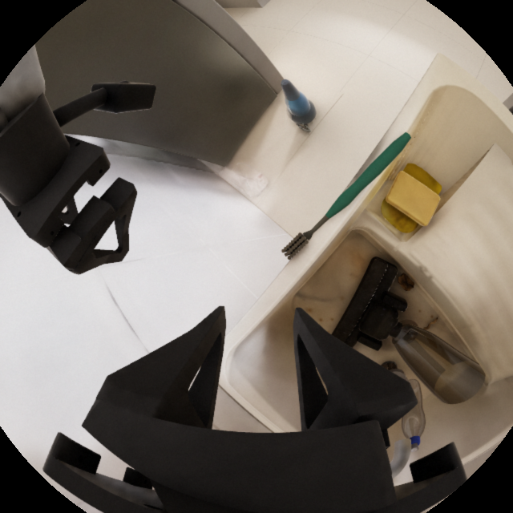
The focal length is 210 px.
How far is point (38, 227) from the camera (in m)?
0.066
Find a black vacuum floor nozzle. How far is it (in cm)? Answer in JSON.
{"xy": [373, 296], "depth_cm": 40.7}
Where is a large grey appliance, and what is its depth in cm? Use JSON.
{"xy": [215, 22], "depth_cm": 42.9}
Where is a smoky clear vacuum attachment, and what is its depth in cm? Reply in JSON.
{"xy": [416, 345], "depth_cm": 32.1}
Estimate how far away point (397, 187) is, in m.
0.225
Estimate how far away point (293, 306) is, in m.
0.511
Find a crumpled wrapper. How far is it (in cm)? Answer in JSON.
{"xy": [240, 179], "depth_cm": 118.8}
